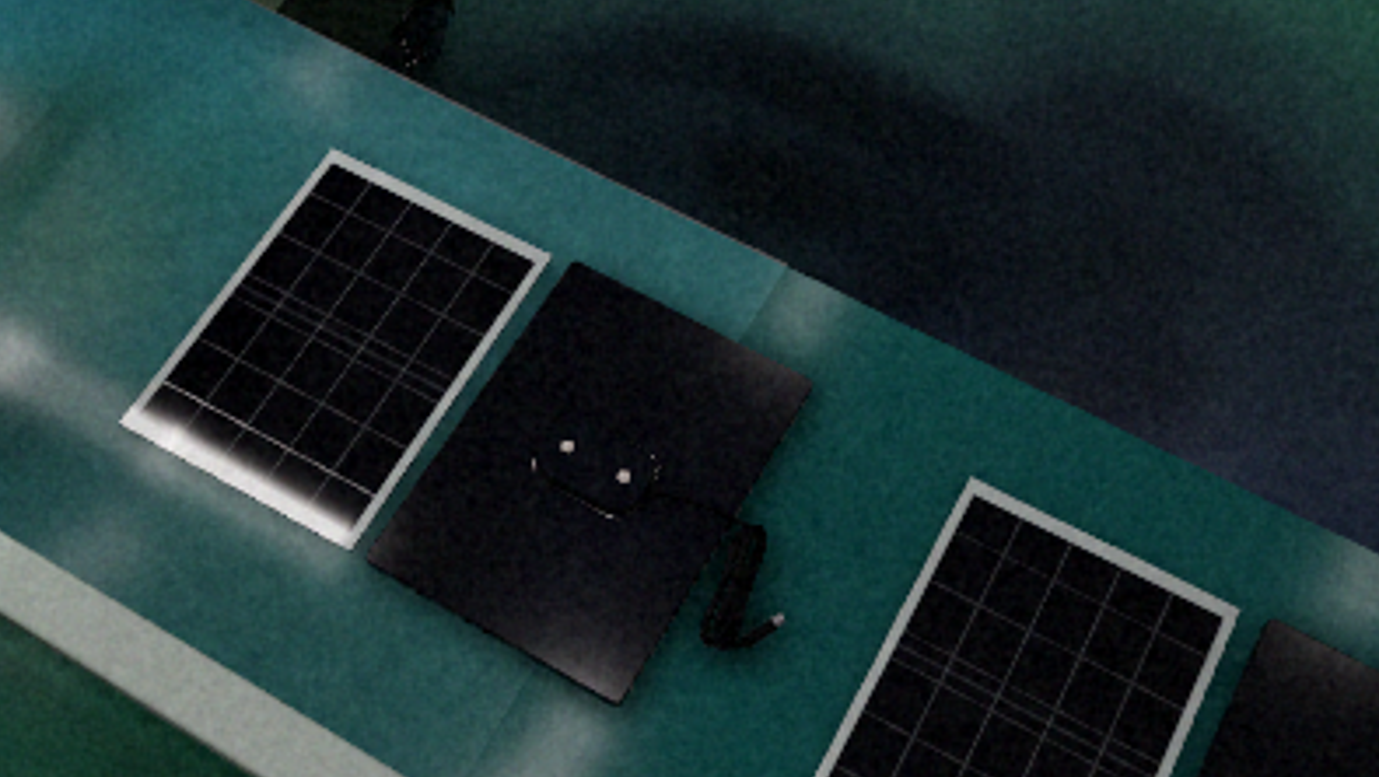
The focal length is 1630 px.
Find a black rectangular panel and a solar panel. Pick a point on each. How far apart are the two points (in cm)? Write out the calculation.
Black rectangular panel: at (638, 393), depth ~ 87.6 cm
Solar panel: at (358, 337), depth ~ 89.9 cm
Difference across the image ~ 15.7 cm
Depth difference = 89.9 - 87.6 = 2.3 cm
Straight-line distance = sqrt(difference across the image**2 + depth difference**2) = sqrt(15.7**2 + 2.3**2) = 15.9 cm
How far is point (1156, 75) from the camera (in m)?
1.867
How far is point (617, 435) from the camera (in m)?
0.860
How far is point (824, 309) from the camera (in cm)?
90.7
